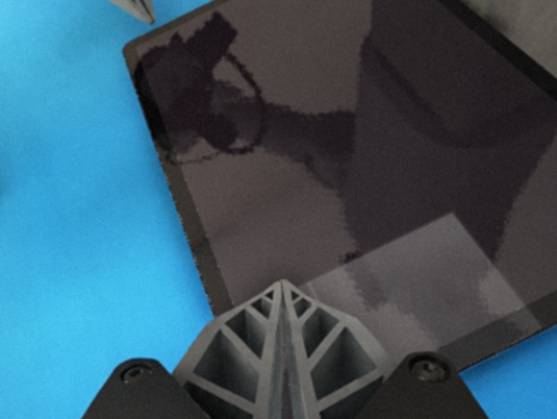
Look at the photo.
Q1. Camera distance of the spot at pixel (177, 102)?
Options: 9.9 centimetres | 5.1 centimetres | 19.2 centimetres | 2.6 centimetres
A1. 19.2 centimetres

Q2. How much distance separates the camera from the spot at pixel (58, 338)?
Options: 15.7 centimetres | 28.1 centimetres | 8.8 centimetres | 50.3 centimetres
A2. 15.7 centimetres

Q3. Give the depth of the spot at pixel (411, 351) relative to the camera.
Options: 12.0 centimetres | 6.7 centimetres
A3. 12.0 centimetres

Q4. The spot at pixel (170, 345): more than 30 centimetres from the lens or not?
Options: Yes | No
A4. No

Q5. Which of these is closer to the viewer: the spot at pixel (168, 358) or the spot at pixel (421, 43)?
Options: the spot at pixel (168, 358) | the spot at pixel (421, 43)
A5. the spot at pixel (168, 358)

